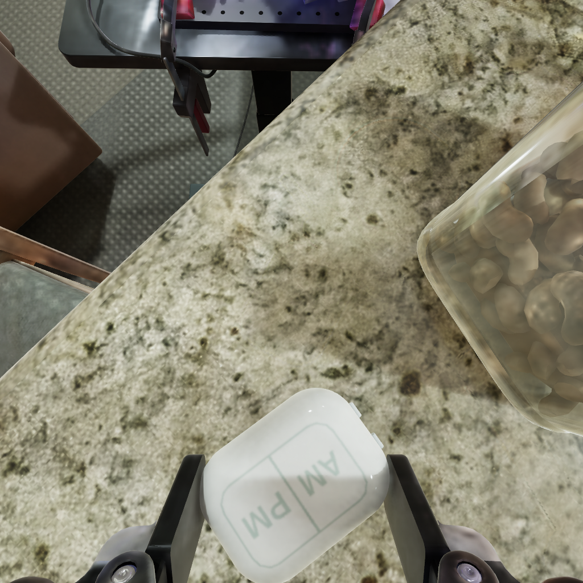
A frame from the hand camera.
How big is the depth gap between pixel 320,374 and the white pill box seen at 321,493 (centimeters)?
6.9 cm
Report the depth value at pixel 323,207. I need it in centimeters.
19.2 cm
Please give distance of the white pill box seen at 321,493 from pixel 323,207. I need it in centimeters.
13.8 cm
